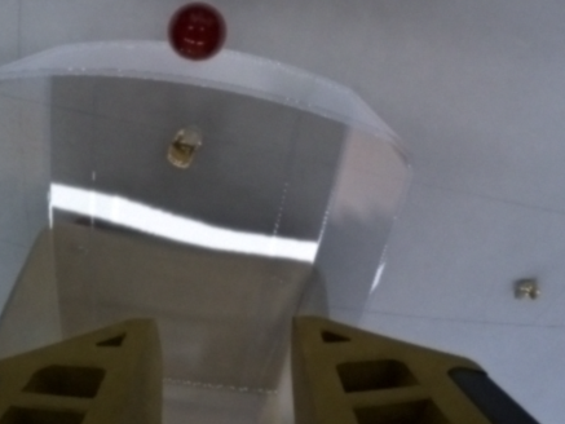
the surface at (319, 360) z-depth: 0.072 metres
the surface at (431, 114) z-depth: 0.180 metres
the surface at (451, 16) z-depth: 0.153 metres
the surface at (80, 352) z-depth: 0.071 metres
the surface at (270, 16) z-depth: 0.153 metres
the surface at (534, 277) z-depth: 0.253 metres
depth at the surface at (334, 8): 0.151 metres
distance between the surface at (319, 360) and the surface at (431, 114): 0.134 metres
